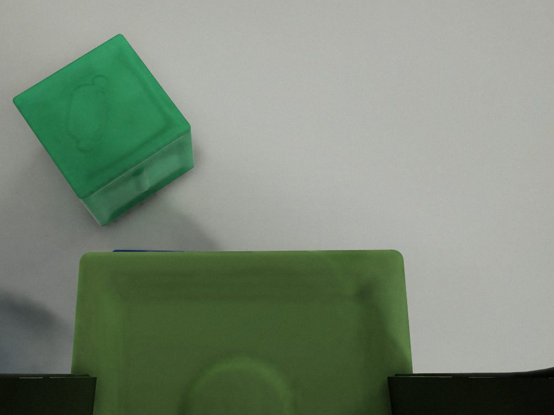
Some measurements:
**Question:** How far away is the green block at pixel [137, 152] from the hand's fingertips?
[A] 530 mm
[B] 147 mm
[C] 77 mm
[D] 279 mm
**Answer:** B

